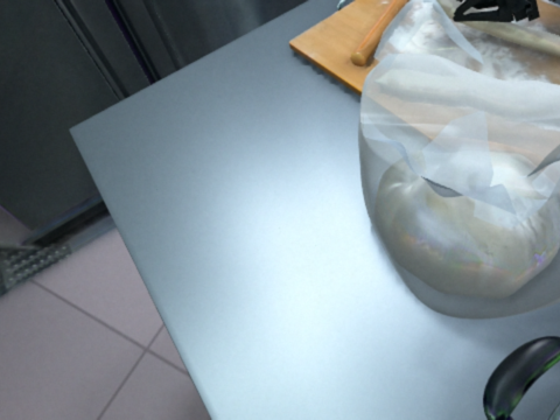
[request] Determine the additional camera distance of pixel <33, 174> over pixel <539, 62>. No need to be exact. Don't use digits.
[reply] Eighty centimetres.
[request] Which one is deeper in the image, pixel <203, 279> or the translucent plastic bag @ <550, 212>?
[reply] Pixel <203, 279>.
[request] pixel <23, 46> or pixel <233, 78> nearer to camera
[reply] Pixel <233, 78>.
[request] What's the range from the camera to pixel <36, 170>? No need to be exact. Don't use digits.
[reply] One hundred forty-two centimetres.
